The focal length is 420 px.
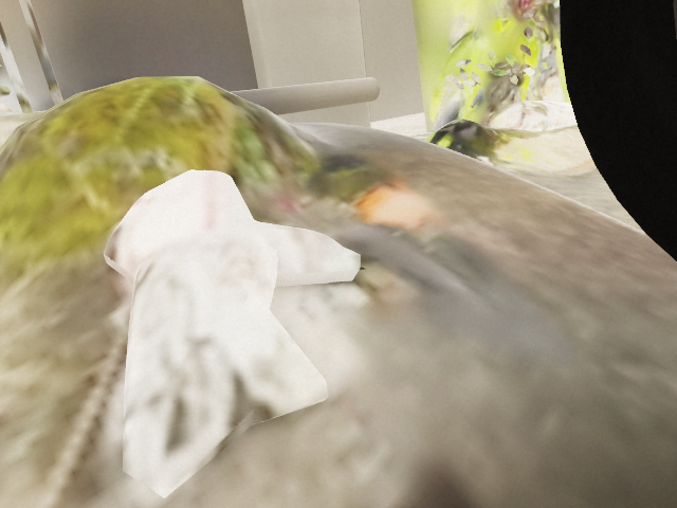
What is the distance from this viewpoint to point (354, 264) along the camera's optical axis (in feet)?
0.815

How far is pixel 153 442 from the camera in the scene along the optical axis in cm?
16.9

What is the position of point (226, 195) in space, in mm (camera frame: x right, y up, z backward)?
(-69, 36, -260)

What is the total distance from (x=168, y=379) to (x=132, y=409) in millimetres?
21

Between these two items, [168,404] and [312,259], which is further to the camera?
[312,259]

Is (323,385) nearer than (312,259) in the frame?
Yes

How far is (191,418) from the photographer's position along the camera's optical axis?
17.3 cm

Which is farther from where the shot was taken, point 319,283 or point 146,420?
point 319,283

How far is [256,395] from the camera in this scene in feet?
0.615

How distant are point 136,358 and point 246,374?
0.056 m

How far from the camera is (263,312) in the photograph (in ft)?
0.682

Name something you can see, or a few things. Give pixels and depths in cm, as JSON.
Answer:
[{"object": "crumpled white bag", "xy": [242, 359], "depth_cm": 18.9}]

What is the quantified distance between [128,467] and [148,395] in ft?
0.092

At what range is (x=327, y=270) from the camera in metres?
0.249

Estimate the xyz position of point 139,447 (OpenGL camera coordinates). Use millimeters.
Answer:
(-81, -78, -171)

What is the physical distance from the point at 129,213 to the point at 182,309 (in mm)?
89

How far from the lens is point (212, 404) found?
0.583ft

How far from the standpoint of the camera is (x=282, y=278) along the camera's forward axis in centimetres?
24.9
